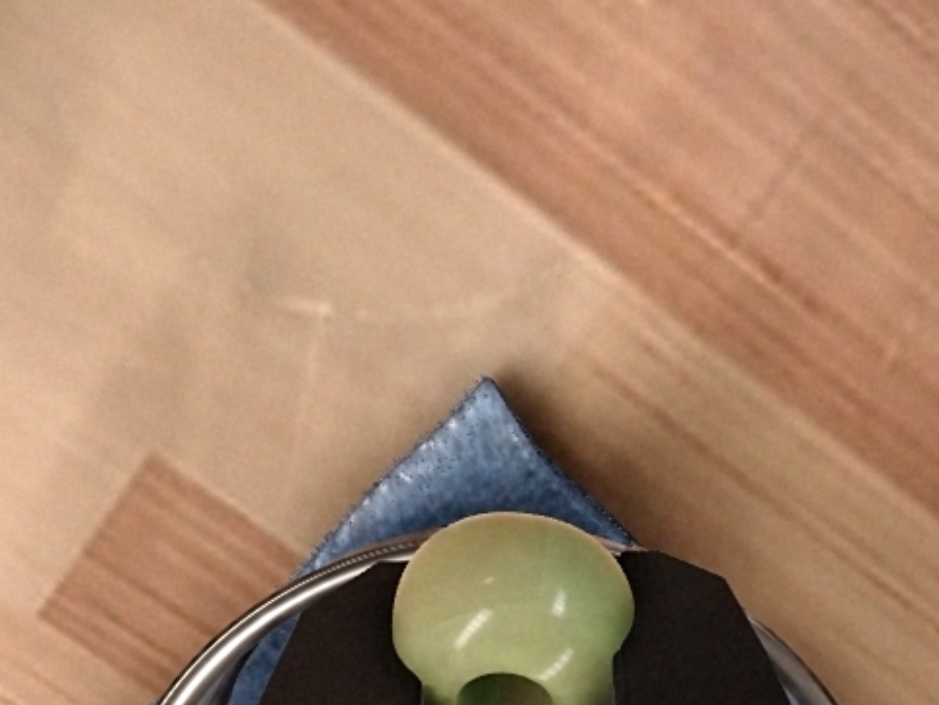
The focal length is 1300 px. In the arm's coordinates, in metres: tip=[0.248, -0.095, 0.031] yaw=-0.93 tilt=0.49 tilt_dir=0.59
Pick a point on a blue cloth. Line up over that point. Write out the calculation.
Blue cloth: at (504, 463)
Going straight down, the gripper lands at: (495, 540)
Error right in the picture ≈ 0.001 m
Error up in the picture ≈ 0.010 m
Picture right, in the arm's axes = (cos(yaw), sin(yaw)) = (cos(-0.93), sin(-0.93)) = (0.598, -0.802)
Picture up, in the arm's axes = (-sin(yaw), cos(yaw)) = (0.802, 0.598)
Move = error right * picture right + error up * picture up = 0.001 * (0.598, -0.802) + 0.010 * (0.802, 0.598) = (0.009, 0.005) m
Goal = tip + move = (0.248, -0.095) + (0.009, 0.005) = (0.257, -0.090) m
Distance to move = sqrt(0.009^2 + 0.005^2) = 0.010 m
Lined up to begin with (within 0.02 m)? 0.010 < 0.02, so yes
